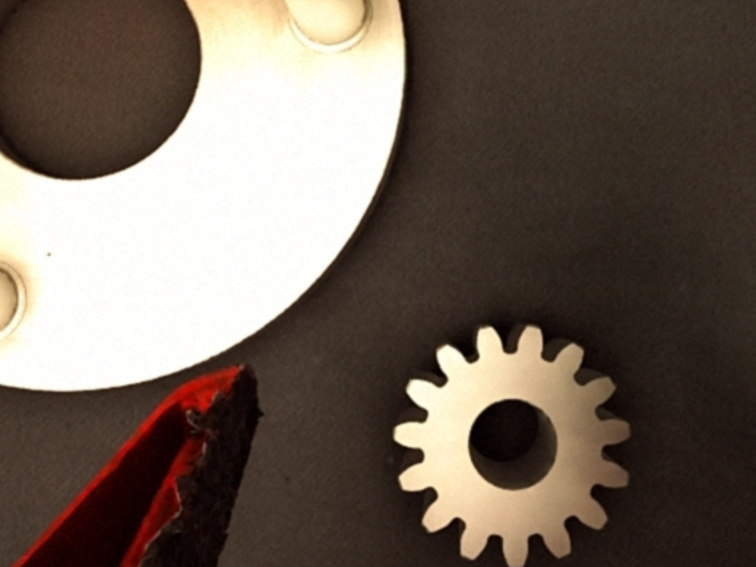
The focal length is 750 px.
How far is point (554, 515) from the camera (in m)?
0.132
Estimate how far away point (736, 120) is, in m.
0.165
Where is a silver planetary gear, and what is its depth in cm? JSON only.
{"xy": [571, 418], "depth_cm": 13.3}
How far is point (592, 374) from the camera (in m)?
0.142
